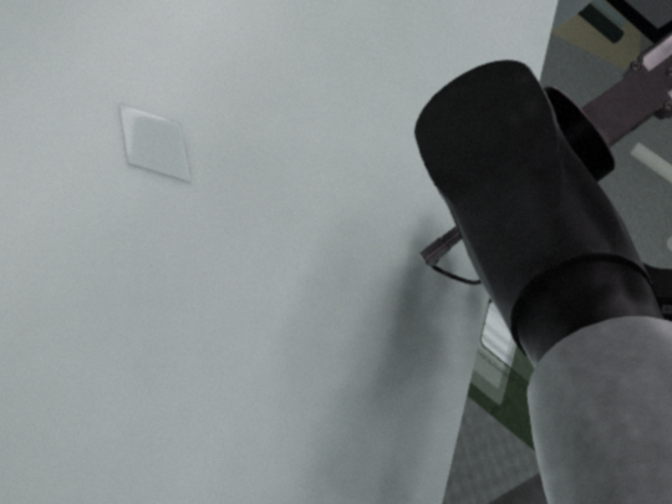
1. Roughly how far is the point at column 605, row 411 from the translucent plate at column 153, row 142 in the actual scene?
Looks like 404 millimeters.
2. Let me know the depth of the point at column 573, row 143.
The camera is 587 millimeters from the point at column 573, row 143.
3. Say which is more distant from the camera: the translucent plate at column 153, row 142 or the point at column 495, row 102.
That would be the translucent plate at column 153, row 142.
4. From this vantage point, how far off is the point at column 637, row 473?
383 millimeters or so.
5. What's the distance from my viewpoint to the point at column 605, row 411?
411 millimeters.
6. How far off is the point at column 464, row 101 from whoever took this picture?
Its depth is about 587 millimeters.
